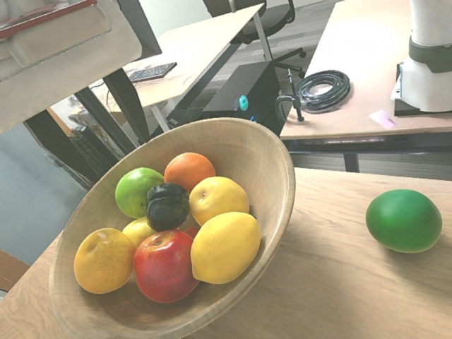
Is it the dark round fruit at (170, 209) or the yellow lemon at (220, 236) that's closer to the camera?
Answer: The yellow lemon
In terms of depth, which comes first from the camera: the golden-yellow fruit at (103, 265) or the keyboard at (159, 71)?
Answer: The golden-yellow fruit
Ignore everything else; how wide is the yellow lemon at (220, 236)?
Answer: 7.3 centimetres
